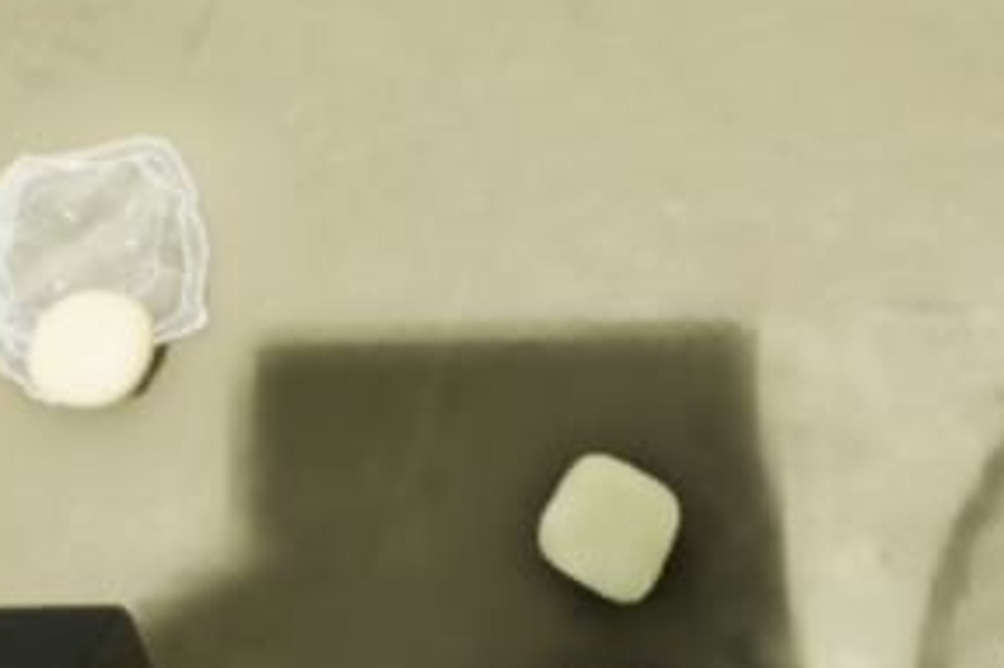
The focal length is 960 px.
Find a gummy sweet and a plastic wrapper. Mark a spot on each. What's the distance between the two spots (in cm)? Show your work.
Gummy sweet: at (99, 351), depth ≈ 18.5 cm
Plastic wrapper: at (89, 232), depth ≈ 20.4 cm
Offset across the image ≈ 2.6 cm
Depth offset = 20.4 - 18.5 = 1.9 cm
Distance = √(offset across the image² + depth offset²) = √(2.6² + 1.9²) = 3.2 cm
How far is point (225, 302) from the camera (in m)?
0.204
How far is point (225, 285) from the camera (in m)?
0.206
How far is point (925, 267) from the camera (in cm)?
20.3
